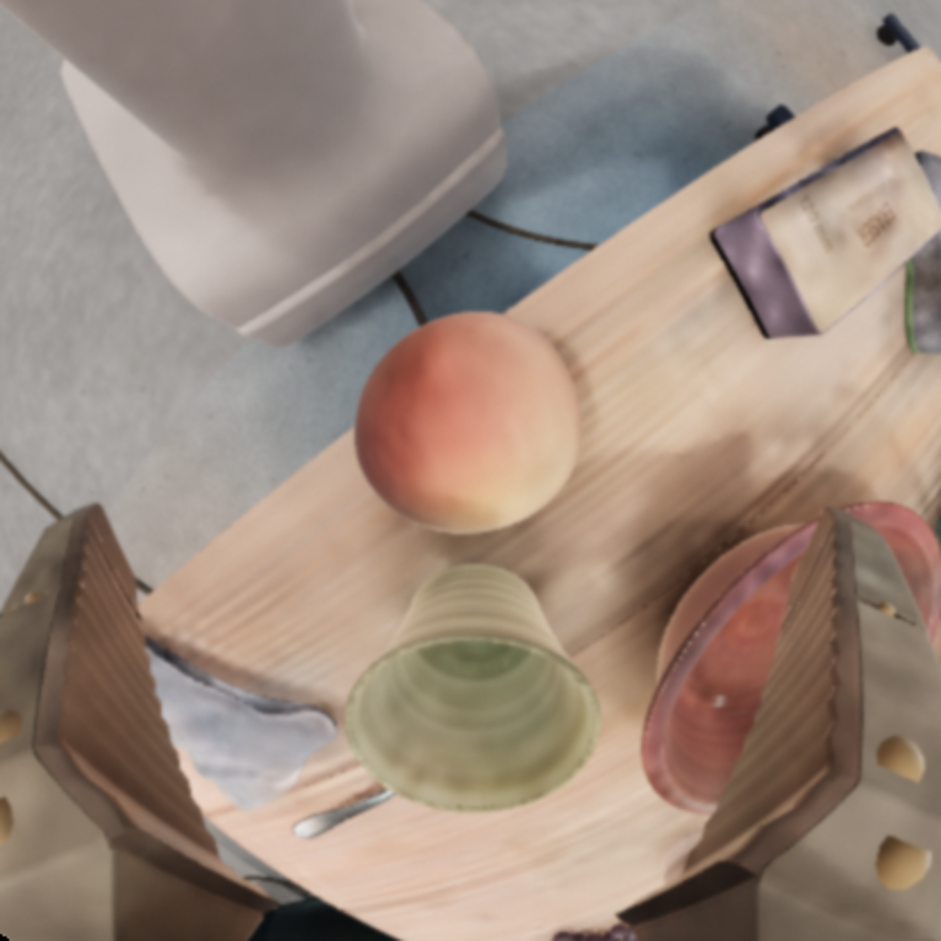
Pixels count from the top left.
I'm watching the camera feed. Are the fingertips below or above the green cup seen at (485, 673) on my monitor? above
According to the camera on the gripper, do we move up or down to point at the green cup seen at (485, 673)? down
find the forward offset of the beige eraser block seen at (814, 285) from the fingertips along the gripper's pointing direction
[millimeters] 74 millimetres
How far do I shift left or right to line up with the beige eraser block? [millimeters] 136 millimetres right
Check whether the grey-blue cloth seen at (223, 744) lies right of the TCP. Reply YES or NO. NO
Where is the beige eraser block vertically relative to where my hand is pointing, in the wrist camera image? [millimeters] 49 millimetres up
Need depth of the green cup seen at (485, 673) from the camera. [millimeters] 205 millimetres
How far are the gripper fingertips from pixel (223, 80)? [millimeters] 264 millimetres
